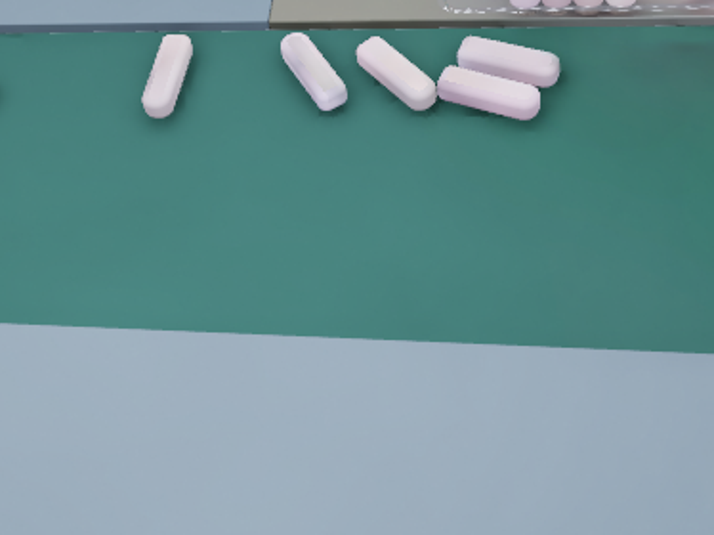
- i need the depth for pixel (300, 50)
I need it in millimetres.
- I'd say 1201 mm.
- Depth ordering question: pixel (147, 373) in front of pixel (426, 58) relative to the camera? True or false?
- True.
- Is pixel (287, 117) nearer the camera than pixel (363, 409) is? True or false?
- False.
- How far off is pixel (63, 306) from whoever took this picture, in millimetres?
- Approximately 1094 mm.
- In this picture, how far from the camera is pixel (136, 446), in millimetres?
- It's roughly 998 mm from the lens.
